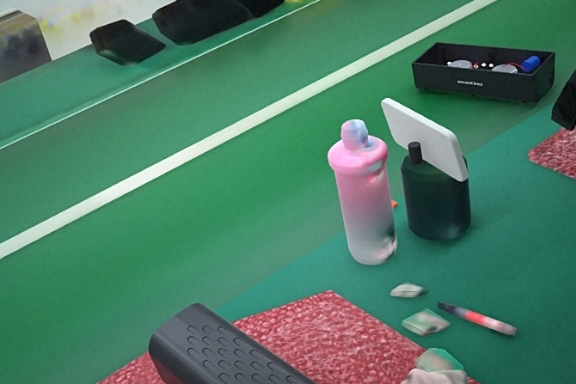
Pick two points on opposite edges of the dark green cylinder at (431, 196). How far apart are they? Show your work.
True size ~ 8.5 cm
Endpoints: (404, 199), (469, 192)
Size in the image = sqrt((469 - 404)**2 + (199 - 192)**2) = 65 px
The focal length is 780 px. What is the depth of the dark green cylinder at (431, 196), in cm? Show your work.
Depth = focal length * true size / size in the image = 780 * 8.5 / 65 = 102.0 cm
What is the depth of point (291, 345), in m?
0.955
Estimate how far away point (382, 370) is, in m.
0.885
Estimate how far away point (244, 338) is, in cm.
86.2
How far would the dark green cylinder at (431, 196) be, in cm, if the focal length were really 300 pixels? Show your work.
Depth = focal length * true size / size in the image = 300 * 8.5 / 65 = 39.2 cm
